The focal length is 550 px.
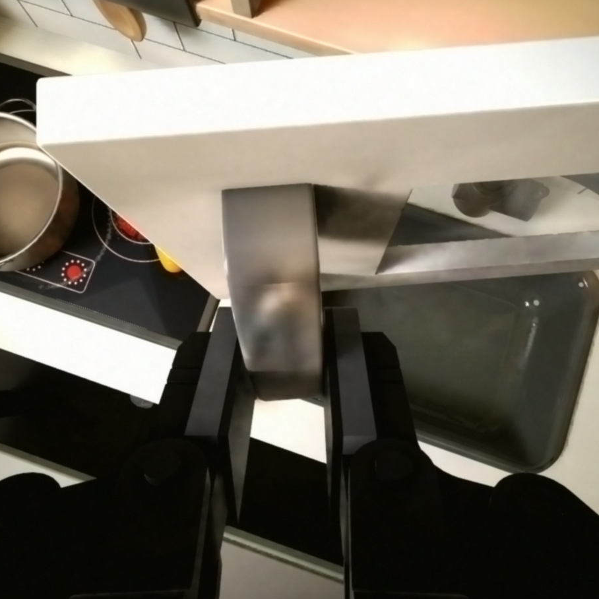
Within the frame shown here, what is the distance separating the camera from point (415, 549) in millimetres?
67

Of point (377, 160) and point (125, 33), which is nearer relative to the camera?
point (377, 160)

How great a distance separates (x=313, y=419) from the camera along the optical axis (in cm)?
44.0

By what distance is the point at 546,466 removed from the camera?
1.388ft

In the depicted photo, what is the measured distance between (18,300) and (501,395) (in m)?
0.423

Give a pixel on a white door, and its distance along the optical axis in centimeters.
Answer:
(192, 155), 6.8 centimeters

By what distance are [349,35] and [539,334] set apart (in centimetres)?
36.9

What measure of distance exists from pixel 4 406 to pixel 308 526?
1.802 feet

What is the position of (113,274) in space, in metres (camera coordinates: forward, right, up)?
(0.457, -0.153, 0.020)

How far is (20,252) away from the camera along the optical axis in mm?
407

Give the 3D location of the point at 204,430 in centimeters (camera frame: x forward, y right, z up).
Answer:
(8.5, -1.4, -2.0)

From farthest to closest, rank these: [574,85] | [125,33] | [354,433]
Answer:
[125,33] → [354,433] → [574,85]

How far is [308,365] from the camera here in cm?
9.6

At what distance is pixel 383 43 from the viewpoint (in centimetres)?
19.8

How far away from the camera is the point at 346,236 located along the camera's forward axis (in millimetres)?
113

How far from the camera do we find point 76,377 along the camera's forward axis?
1.007m

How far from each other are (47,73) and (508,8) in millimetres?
422

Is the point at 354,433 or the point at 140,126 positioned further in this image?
the point at 354,433
